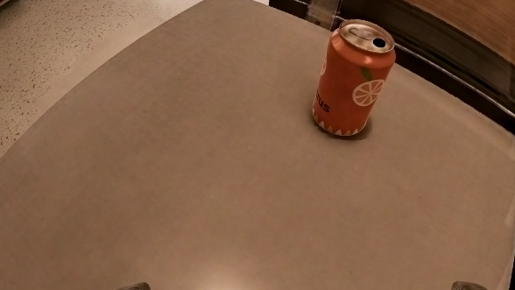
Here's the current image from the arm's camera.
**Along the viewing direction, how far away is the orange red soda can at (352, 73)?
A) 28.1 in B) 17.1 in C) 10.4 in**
C

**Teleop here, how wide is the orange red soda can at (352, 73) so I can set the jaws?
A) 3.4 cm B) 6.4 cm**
B

